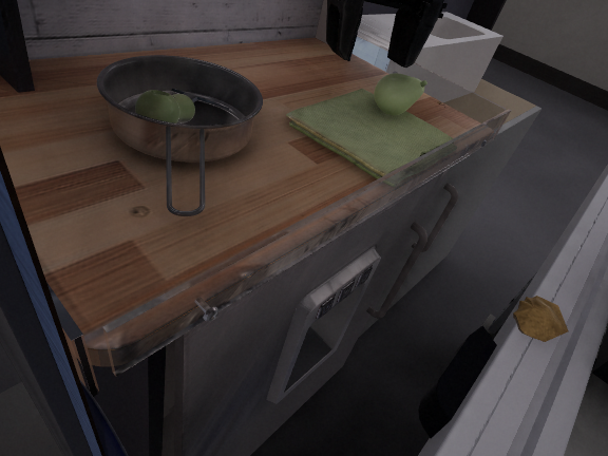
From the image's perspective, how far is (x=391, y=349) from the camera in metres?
0.809

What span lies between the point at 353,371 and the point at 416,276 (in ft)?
0.809

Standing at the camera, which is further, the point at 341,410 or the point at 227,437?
the point at 341,410

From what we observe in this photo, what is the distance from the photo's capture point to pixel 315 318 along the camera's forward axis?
1.182ft

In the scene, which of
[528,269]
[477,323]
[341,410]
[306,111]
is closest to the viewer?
[306,111]

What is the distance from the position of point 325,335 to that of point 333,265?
191 millimetres

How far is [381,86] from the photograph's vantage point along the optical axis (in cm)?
33.1

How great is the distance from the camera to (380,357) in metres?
0.791

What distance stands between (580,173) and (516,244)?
2.616 feet

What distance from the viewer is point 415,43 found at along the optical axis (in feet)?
0.955

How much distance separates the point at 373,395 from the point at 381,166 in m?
0.577

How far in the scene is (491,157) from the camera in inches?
26.53

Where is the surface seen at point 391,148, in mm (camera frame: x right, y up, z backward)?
(68, 62, -304)

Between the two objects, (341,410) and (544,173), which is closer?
(341,410)

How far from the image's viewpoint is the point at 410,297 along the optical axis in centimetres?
93.0

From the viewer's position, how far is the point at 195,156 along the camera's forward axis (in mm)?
239

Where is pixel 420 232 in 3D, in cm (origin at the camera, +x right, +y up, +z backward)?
(13.8, -0.6, -45.9)
